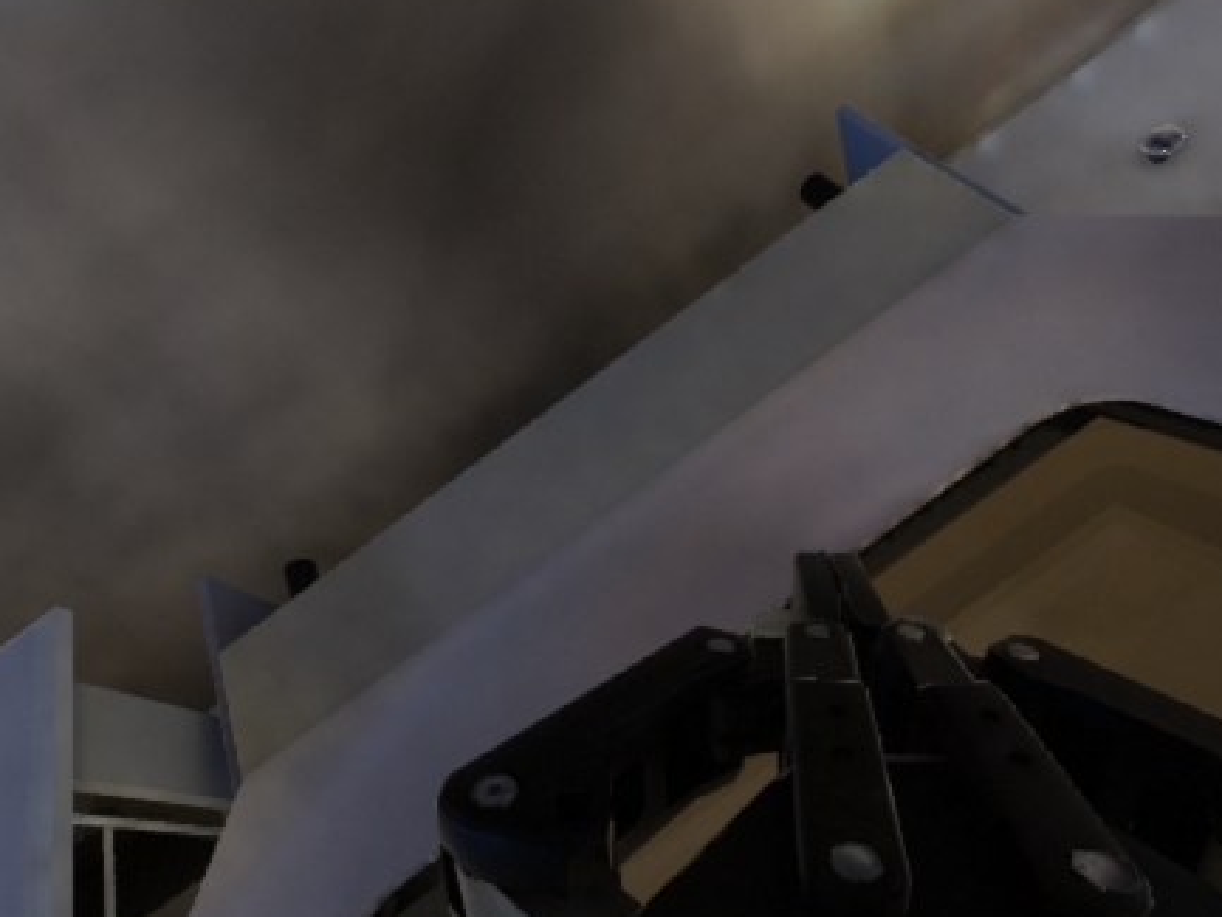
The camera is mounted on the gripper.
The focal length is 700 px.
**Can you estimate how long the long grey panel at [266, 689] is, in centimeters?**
Probably 71.7 centimetres.

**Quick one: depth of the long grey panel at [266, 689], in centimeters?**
Somewhere near 55.8 centimetres.

